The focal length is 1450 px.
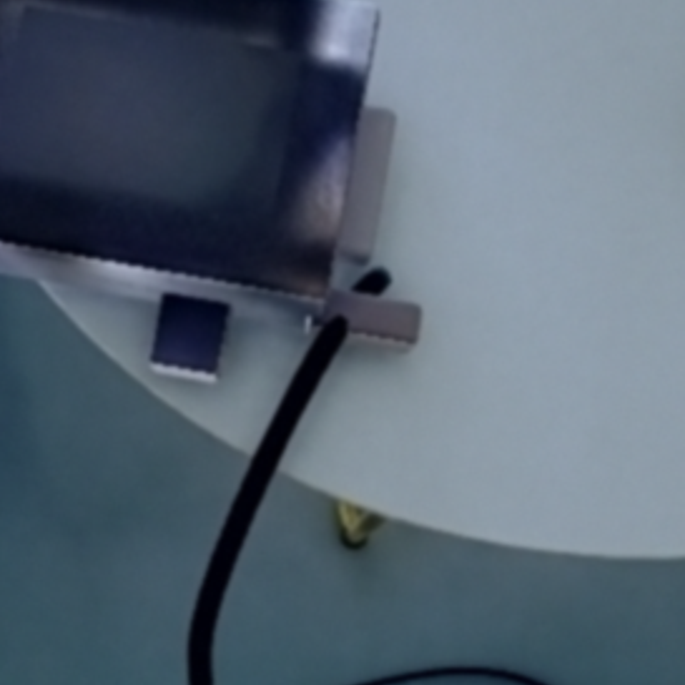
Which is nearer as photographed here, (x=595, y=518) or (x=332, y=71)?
(x=332, y=71)

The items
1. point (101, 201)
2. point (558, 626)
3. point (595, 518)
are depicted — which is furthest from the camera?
point (558, 626)

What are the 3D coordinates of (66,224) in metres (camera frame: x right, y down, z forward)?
(-0.081, -0.035, 0.422)

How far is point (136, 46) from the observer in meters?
0.432

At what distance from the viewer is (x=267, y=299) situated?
1.418 ft

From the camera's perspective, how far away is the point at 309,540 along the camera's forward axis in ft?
3.723

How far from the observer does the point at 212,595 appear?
0.462 m

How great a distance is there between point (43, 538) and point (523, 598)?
0.377m

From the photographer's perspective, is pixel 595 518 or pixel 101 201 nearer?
pixel 101 201

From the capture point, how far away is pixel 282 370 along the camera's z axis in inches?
18.49

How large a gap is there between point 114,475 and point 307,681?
219 millimetres

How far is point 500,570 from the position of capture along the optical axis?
1138 millimetres

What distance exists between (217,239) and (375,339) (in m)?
0.061

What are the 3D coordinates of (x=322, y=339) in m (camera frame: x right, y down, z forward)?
(-0.006, -0.001, 0.443)

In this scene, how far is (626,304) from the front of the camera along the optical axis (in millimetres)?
479

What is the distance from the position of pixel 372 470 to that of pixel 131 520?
0.695m

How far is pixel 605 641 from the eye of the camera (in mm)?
1133

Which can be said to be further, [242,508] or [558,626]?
[558,626]

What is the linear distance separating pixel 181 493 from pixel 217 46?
73.9 centimetres

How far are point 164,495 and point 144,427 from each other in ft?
0.184

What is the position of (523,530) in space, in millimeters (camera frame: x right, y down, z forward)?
(57, 60, 465)

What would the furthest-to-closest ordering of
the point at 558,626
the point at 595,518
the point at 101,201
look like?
the point at 558,626 → the point at 595,518 → the point at 101,201

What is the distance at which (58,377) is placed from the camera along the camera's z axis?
1.146 m
